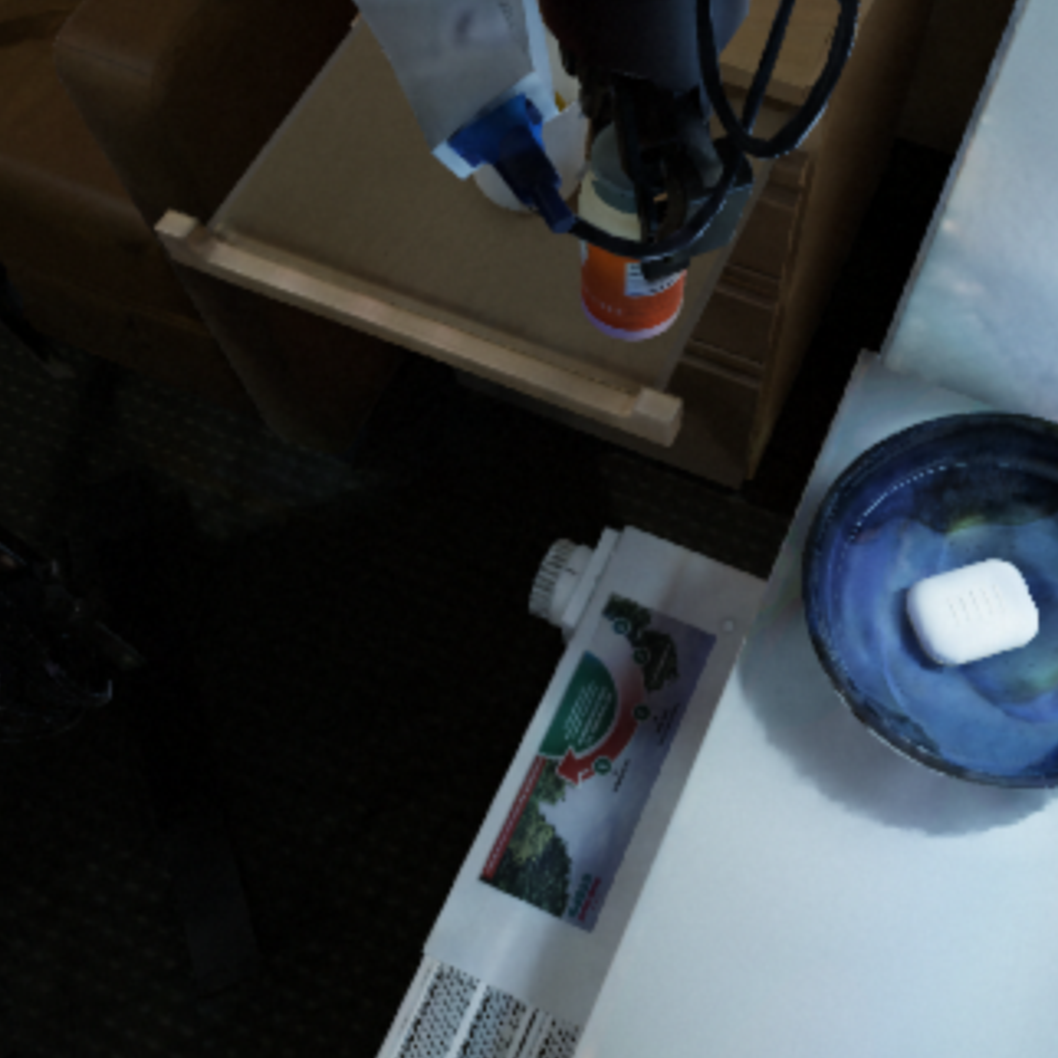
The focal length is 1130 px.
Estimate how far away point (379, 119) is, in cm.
83.7
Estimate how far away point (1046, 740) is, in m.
0.539
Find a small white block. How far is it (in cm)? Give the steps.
Location: (1000, 612)
Endpoints: (913, 630), (1031, 594)
Span in the image = sqrt((1031 - 913)**2 + (630 - 594)**2) = 123 px
Actual span ~ 6.1 cm
Distance = focal length * actual span / span in the image = 1130 * 6.1 / 123 = 56.0 cm
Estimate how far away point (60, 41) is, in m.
0.868
